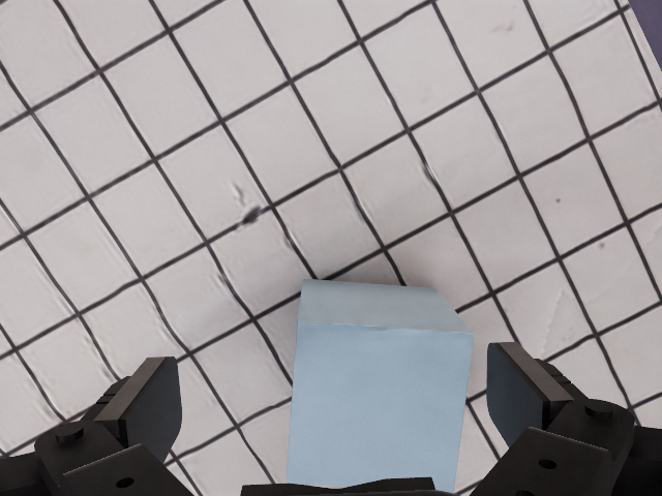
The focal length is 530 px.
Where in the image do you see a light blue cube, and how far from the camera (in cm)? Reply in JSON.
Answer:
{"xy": [396, 404], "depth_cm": 21.0}

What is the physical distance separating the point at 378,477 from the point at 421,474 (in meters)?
0.018

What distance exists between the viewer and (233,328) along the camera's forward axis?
27.5 cm

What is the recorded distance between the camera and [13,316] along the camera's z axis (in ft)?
0.891

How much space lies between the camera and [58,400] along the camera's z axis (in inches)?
10.92

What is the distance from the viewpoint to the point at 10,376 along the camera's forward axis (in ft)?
0.907

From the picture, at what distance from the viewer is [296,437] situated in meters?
0.212

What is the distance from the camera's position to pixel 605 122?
0.259 m

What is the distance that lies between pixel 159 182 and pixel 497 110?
0.169 meters

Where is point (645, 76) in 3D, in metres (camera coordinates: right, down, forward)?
(0.153, -0.083, 0.256)

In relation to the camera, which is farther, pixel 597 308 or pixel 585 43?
pixel 597 308

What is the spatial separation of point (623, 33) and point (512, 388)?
209 mm

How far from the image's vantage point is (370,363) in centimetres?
20.7

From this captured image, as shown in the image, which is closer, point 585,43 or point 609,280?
point 585,43

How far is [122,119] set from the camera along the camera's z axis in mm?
255

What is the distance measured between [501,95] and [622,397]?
0.175 metres

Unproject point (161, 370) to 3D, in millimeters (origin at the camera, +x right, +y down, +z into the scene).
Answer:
(-42, 31, 132)
